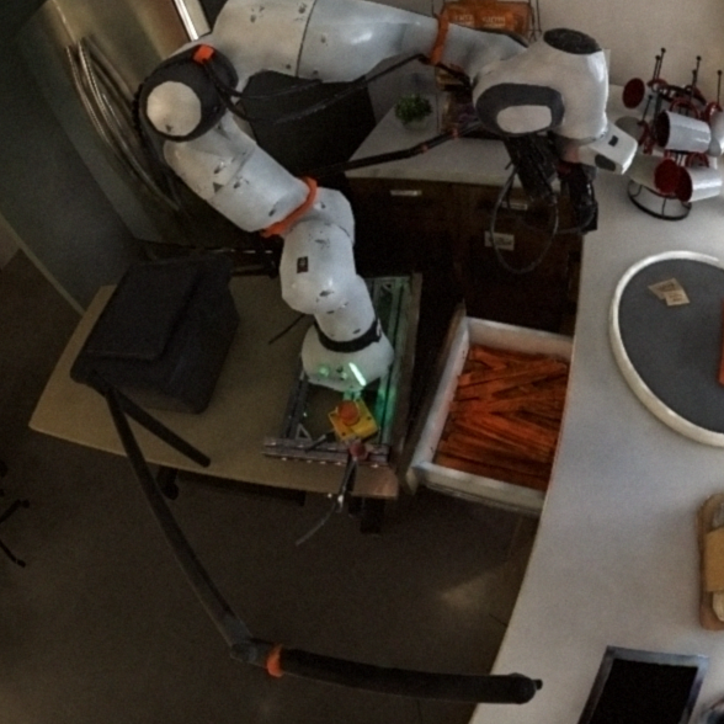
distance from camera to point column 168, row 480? Looks like 1.563 m.
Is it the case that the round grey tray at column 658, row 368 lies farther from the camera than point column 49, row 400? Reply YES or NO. NO.
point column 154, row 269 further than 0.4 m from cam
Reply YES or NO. YES.
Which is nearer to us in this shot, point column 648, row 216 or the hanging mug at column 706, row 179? That would be the hanging mug at column 706, row 179.
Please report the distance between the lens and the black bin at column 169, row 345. The camera is 0.851 m from the black bin at column 169, row 345.
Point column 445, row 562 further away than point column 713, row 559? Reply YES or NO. YES.
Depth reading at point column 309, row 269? 0.569 m from the camera.
